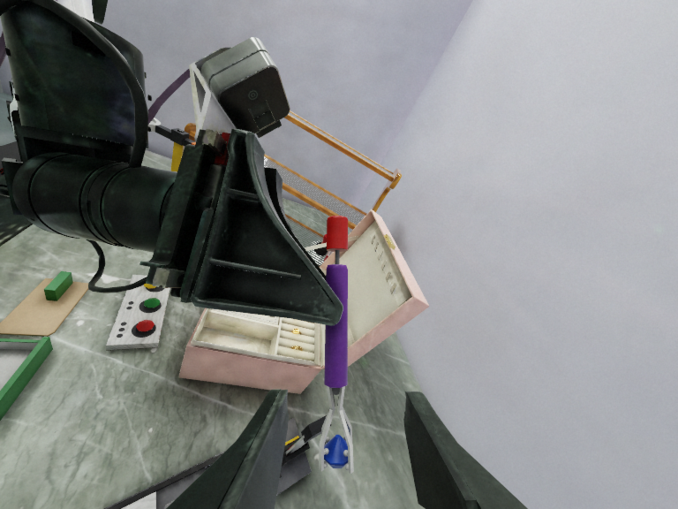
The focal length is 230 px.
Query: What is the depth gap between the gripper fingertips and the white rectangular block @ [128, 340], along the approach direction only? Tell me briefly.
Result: Around 20.5 cm forward.
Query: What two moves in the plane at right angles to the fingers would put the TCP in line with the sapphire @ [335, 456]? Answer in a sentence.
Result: You'd go 0.3 cm left and 4.5 cm down.
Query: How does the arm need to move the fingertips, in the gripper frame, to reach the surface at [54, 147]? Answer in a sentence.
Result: The move is 18.8 cm left, 13.9 cm up and 5.9 cm forward.
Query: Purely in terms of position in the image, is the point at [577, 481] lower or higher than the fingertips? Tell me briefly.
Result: In the image, the point at [577, 481] appears lower than the fingertips.
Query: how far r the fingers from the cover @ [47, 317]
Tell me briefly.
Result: About 41.2 cm from the cover @ [47, 317].
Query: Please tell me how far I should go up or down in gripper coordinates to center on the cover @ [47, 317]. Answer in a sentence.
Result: The up/down offset of the cover @ [47, 317] from the tool axis, in the gripper's frame, is 1.2 cm down.
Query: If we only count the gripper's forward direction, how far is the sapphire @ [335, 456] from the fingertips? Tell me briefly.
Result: Something like 3.5 cm.
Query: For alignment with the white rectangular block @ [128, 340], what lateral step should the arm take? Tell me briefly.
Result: 27.6 cm left.
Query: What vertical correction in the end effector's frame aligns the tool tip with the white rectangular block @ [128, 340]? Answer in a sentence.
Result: The up/down move of the end effector in its own frame that lines it up with the white rectangular block @ [128, 340] is 4.6 cm down.
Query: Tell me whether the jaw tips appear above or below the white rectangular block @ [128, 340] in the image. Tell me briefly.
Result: In the image, the jaw tips are below the white rectangular block @ [128, 340].
